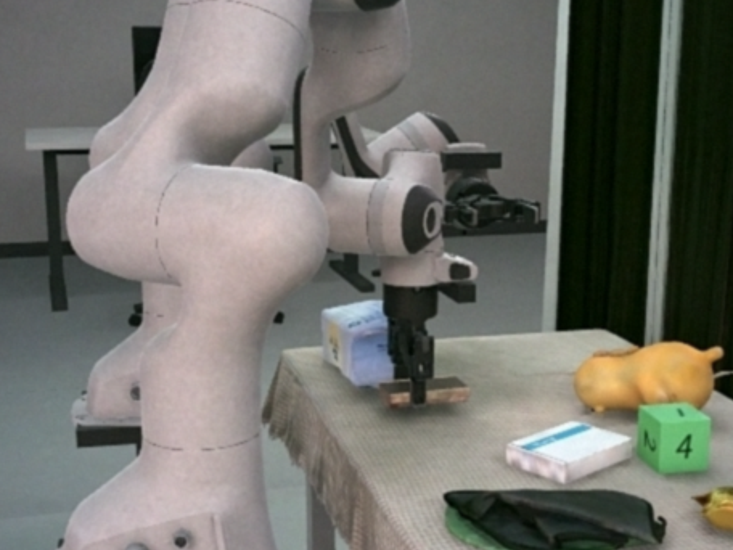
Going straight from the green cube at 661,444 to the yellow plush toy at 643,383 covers 0.18 m.
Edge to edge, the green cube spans 0.09 m.
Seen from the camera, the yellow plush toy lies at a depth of 1.60 m.
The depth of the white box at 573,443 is 1.46 m.
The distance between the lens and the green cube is 1.42 m.
